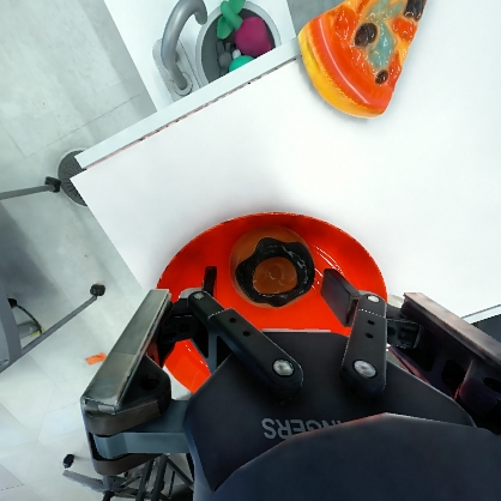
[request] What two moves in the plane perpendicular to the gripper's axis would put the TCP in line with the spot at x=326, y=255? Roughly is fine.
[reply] In the gripper frame, pointing the fingers straight at the spot at x=326, y=255 calls for a shift of 5 centimetres to the right and 1 centimetre up.
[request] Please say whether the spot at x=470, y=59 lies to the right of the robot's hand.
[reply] Yes.
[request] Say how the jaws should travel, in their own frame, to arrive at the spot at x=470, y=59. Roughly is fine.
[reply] You'd move 12 centimetres to the right, 13 centimetres up and 1 centimetre forward.
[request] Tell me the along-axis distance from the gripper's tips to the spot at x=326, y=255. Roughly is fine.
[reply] The spot at x=326, y=255 is 1 centimetre ahead.
